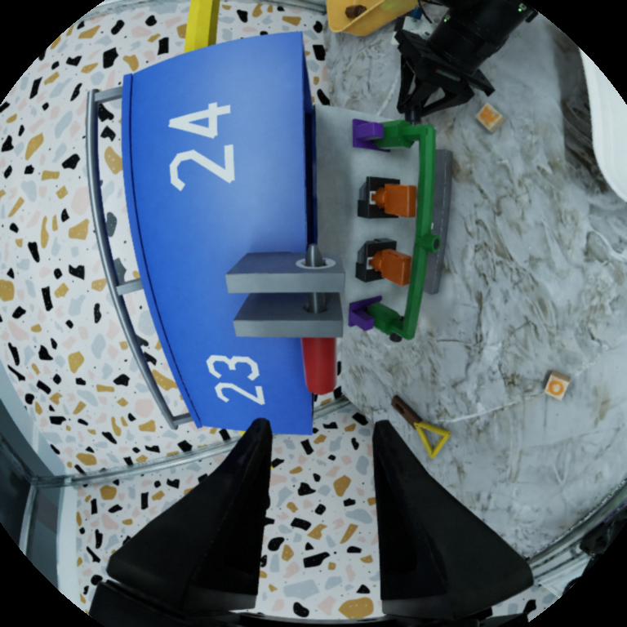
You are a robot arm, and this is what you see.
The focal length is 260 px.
If I'm looking through this camera, how far away is the point at (465, 460)? (in m) Round it. Tell me briefly.
0.37 m.
distance camera the small wooden block at (556, 384)
(in m) Round it. Tell me briefly.
0.21 m, roughly.
Kindly provide the distance between the red cylinder at (321, 366) and the clip at (364, 127). (in m) Round it. Tell me briefly.
0.21 m or so.
How far off is the clip at (364, 127) from whoever took this picture? (in m) Round it. Tell me briefly.
I'd say 0.19 m.
What's the depth to the long green bar at (402, 135)? (in m) Round it. Tell me briefly.
It's roughly 0.19 m from the lens.
ok so the point at (86, 475) and the red cylinder at (321, 366), which one is further away from the camera in this shot
Tell me briefly.
The point at (86, 475) is deeper.
Okay, the point at (443, 380) versus the point at (394, 320): which one's closer to the camera? Tell me briefly.
The closer one is the point at (394, 320).
Who is nearer to the camera, the point at (349, 86) or the point at (499, 193)? Tell me briefly.
The closer one is the point at (499, 193).
